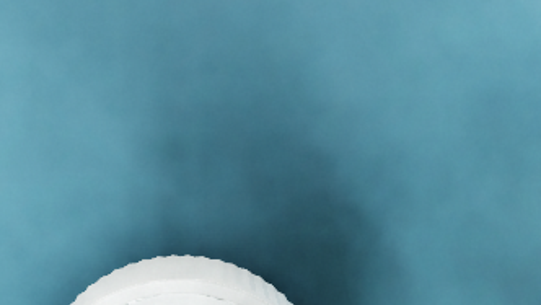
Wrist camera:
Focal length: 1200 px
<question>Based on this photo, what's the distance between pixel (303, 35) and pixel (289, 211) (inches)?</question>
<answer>~0.9in.</answer>
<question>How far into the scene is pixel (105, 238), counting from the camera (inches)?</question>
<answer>~6.3in.</answer>
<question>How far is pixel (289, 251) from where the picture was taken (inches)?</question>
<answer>~6.4in.</answer>
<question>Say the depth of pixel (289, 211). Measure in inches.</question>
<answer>~6.3in.</answer>
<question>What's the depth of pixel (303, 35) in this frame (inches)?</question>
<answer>~6.1in.</answer>
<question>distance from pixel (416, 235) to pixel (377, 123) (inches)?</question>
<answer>~0.6in.</answer>
